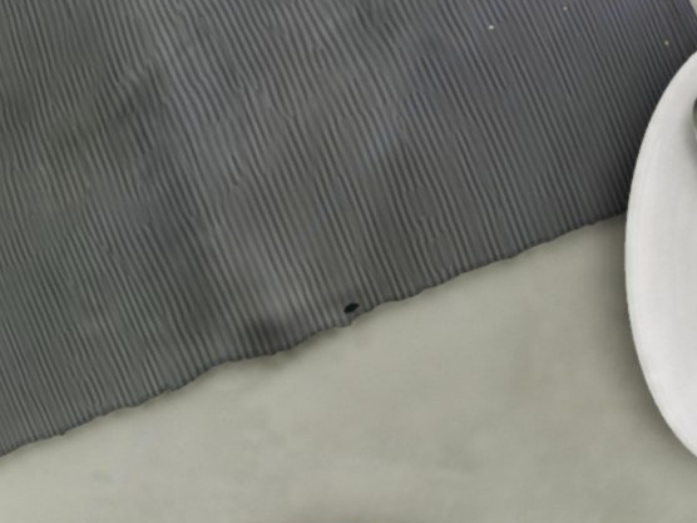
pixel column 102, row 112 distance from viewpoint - 207 millimetres
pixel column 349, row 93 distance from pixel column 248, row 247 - 67 millimetres
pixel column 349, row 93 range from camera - 210 millimetres
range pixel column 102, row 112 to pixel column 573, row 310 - 196 millimetres
